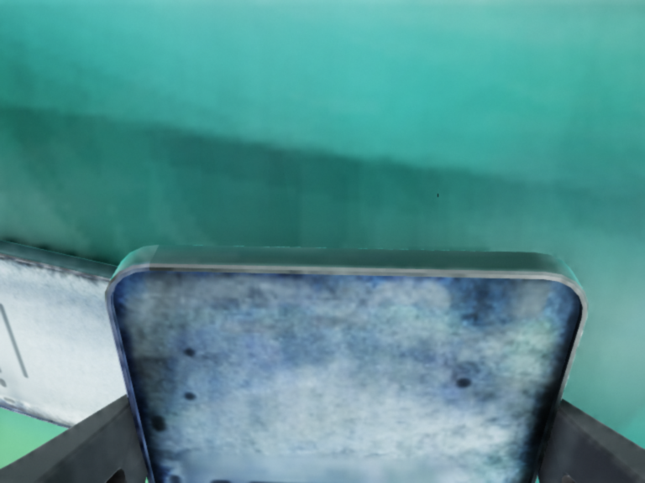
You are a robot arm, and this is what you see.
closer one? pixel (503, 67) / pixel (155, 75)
pixel (503, 67)
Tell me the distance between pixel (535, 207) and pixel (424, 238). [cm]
2.5
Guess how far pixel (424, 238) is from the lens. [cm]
13.4
